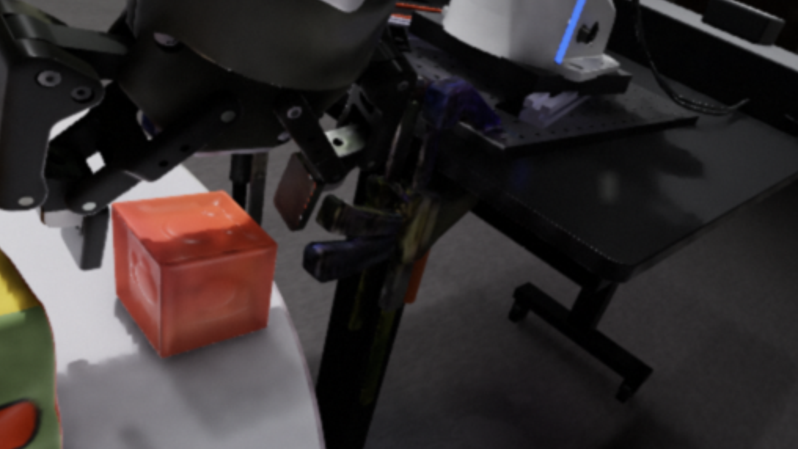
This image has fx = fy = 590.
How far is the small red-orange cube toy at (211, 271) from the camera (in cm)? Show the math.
Real size ≈ 8.0 cm
Endpoints: (114, 282), (274, 264)
Apparent size = √((274 − 114)² + (282 − 264)²) = 161 px
Distance from the camera = focal length × real size ÷ apparent size = 590 × 8.0 ÷ 161 = 29.3 cm
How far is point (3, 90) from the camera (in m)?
0.155
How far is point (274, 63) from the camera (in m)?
0.169
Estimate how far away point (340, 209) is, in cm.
40.7
